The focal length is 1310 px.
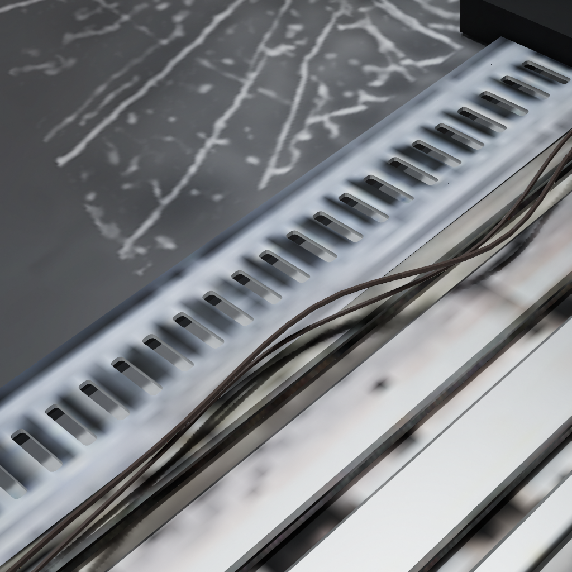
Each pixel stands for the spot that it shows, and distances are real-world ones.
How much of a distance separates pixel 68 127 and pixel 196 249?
77mm

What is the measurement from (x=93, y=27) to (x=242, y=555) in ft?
0.79

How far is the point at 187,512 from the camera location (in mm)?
303

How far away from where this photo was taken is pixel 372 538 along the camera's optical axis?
294 millimetres

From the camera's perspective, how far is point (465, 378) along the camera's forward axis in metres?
0.34

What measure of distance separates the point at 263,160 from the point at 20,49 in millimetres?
111

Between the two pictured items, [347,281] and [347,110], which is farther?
[347,110]

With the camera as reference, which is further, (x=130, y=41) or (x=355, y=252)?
(x=130, y=41)

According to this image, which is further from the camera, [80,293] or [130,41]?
[130,41]

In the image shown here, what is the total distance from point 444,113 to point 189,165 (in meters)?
0.08

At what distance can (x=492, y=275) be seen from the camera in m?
0.35

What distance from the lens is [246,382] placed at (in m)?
0.33

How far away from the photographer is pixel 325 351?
33.7cm

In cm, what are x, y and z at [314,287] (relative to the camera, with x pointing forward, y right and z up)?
(35.4, 0.8, -0.1)

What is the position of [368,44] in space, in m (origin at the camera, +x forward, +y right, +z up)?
(0.447, 0.028, 0.082)

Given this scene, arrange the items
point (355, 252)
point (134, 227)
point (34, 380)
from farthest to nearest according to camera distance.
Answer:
point (134, 227) > point (355, 252) > point (34, 380)

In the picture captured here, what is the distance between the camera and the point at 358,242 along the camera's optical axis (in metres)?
0.37

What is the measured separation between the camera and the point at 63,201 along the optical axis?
0.40 metres

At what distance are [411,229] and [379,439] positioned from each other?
76 mm

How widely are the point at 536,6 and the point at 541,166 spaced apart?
0.08 m

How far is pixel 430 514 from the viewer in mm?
298

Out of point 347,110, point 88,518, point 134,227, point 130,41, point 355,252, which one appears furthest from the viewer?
point 130,41

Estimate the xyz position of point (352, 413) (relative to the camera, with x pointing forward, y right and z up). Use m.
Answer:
(0.321, 0.016, -0.031)
